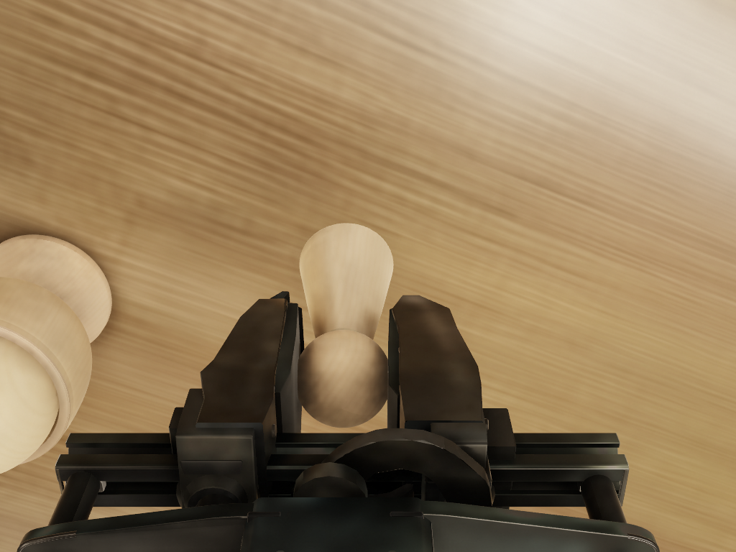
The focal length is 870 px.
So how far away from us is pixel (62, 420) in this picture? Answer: It's 0.232 meters away.
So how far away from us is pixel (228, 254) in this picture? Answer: It's 0.273 meters away.
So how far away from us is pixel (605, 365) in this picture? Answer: It's 0.293 meters away.
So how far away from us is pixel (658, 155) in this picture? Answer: It's 0.259 meters away.
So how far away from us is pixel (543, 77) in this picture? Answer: It's 0.248 meters away.
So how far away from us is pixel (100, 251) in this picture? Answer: It's 0.273 meters away.
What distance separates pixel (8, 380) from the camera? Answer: Looks like 0.214 meters.
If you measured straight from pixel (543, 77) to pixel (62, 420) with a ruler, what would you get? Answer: The distance is about 0.163 meters.
